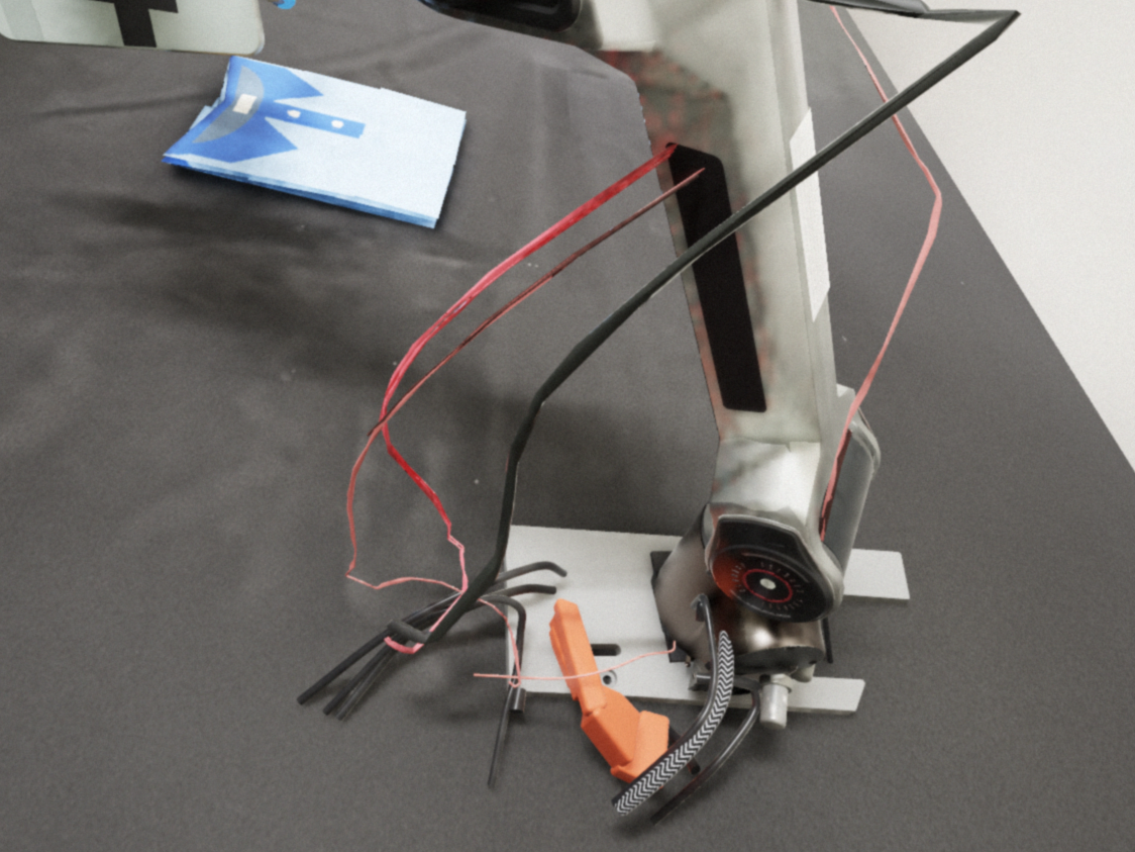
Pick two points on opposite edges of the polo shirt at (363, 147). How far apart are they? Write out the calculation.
Real size ~ 21.7 cm
Edges: (203, 108), (453, 169)
Size in the image = sqrt((453 - 203)**2 + (169 - 108)**2) = 257 px
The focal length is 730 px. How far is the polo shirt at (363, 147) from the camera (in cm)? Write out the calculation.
Depth = focal length * real size / size in the image = 730 * 21.7 / 257 = 61.6 cm
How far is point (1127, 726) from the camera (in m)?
0.48
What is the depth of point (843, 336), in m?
0.65
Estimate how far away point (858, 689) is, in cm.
43.9
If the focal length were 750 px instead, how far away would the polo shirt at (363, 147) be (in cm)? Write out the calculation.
Depth = focal length * real size / size in the image = 750 * 21.7 / 257 = 63.3 cm
